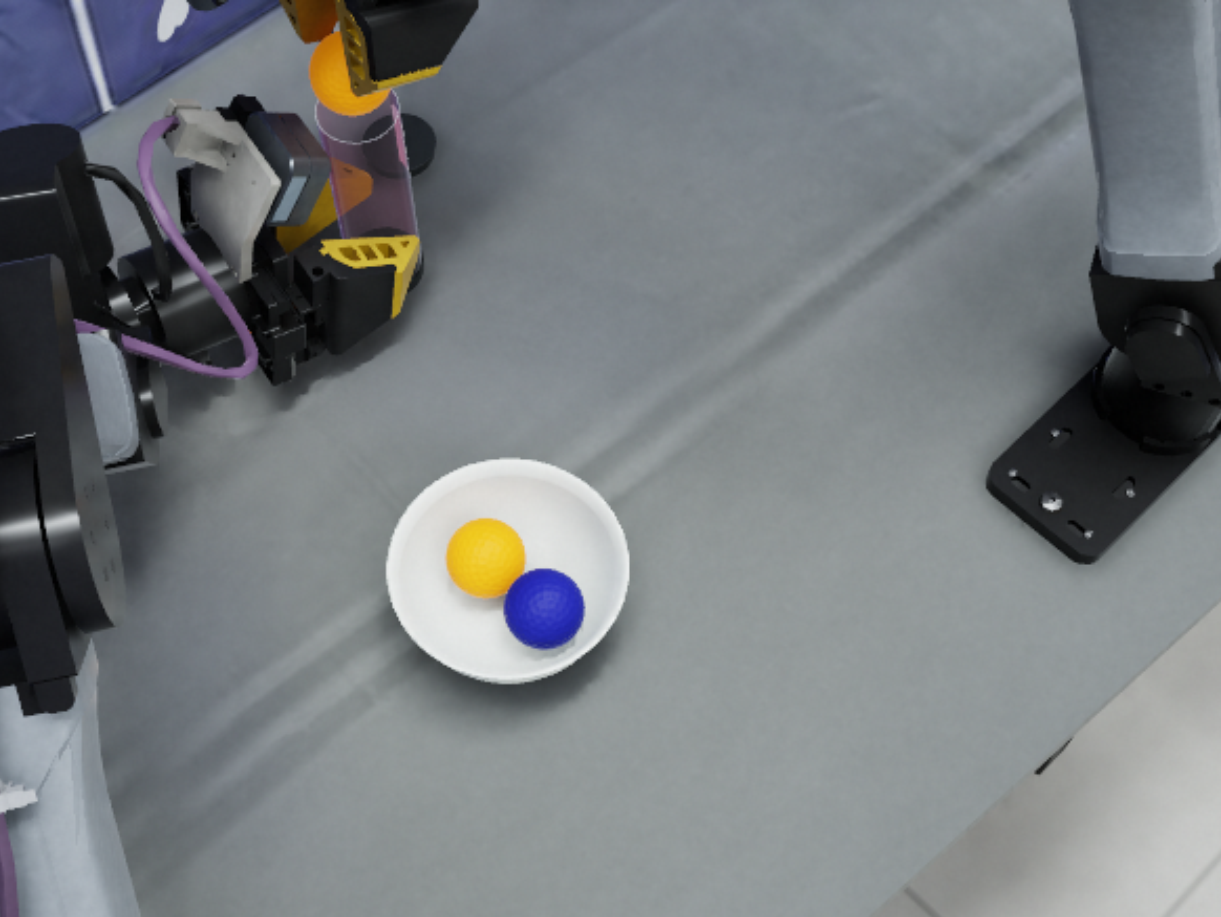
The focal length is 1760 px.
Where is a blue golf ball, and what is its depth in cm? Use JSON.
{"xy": [552, 615], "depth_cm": 81.6}
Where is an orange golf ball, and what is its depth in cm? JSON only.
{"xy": [502, 561], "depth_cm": 82.9}
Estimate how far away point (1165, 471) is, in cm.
88.4
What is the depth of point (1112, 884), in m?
1.542
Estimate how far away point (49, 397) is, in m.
0.539
